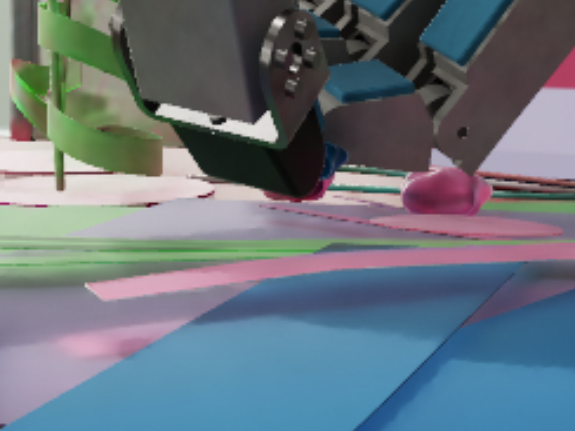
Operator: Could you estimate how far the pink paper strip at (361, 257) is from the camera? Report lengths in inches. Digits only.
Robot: 10.4
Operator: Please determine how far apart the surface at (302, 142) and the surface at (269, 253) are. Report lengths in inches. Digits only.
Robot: 0.9
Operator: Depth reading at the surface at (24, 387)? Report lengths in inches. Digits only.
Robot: 8.9
